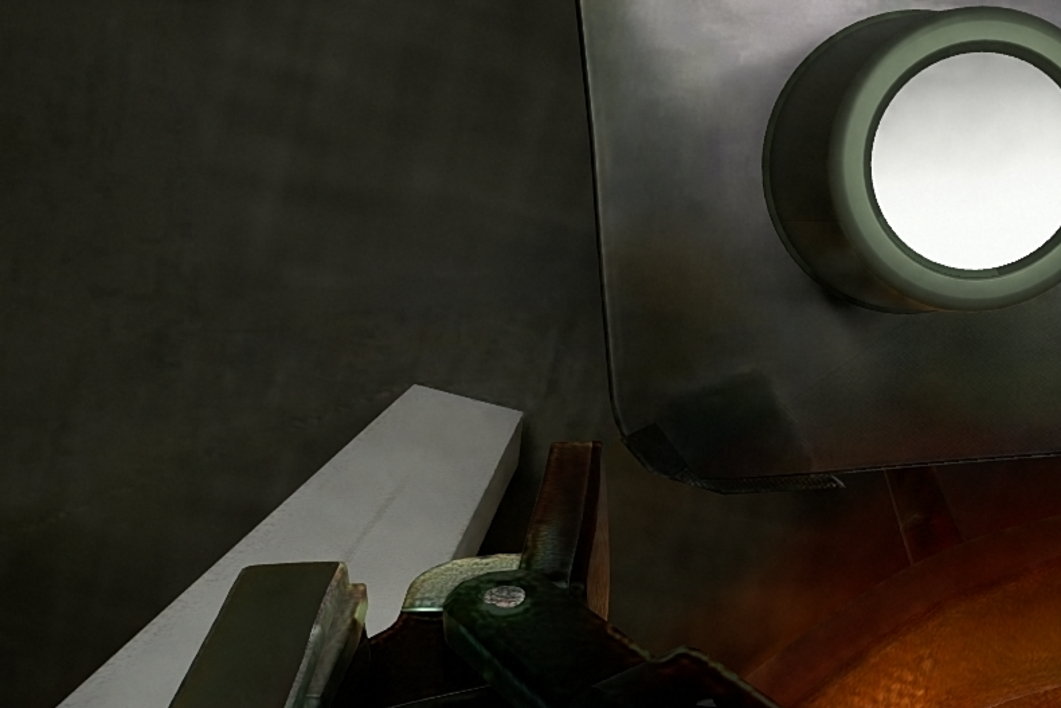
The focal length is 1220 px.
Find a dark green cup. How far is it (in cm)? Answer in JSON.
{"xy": [1014, 108], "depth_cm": 21.3}
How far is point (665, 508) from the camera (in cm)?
107.3
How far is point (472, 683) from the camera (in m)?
0.11
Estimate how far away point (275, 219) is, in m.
1.03
